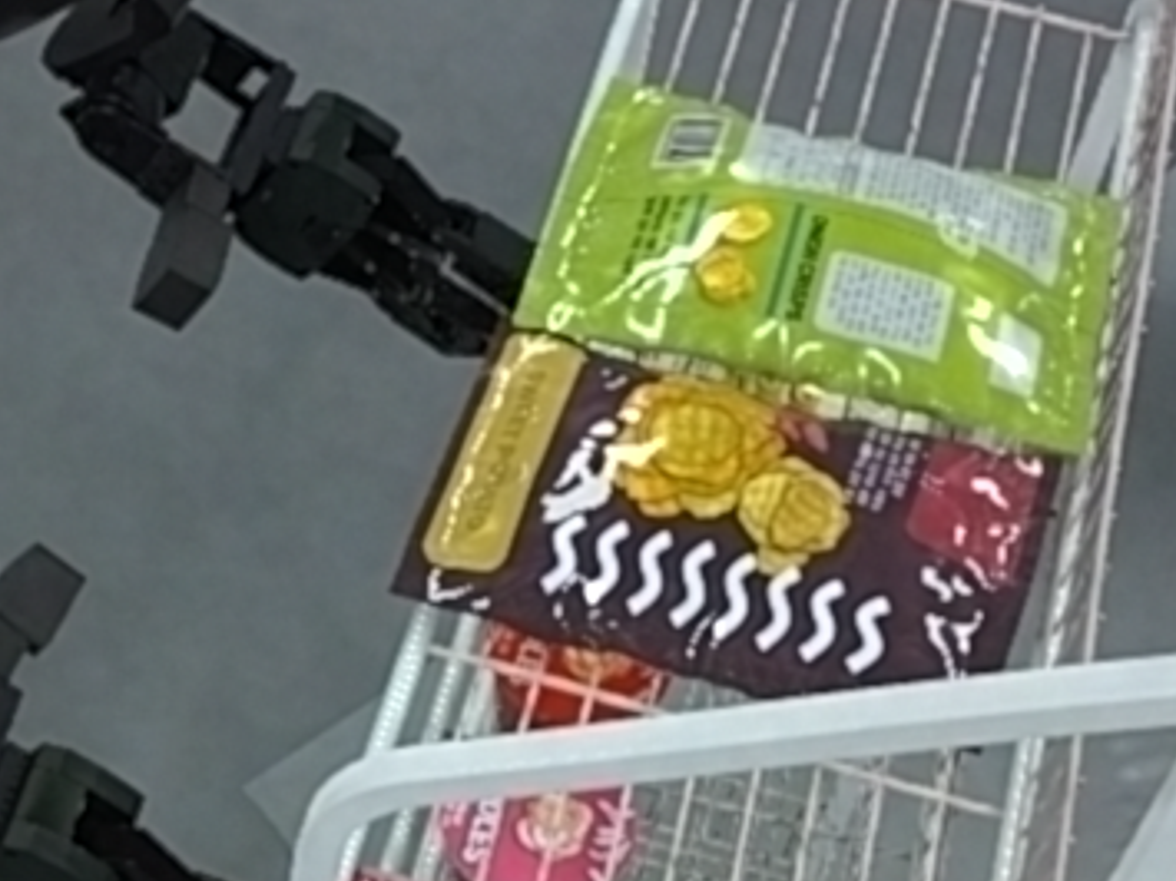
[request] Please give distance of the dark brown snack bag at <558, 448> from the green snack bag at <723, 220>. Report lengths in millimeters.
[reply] around 139 millimetres
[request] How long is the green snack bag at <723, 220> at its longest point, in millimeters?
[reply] around 241 millimetres
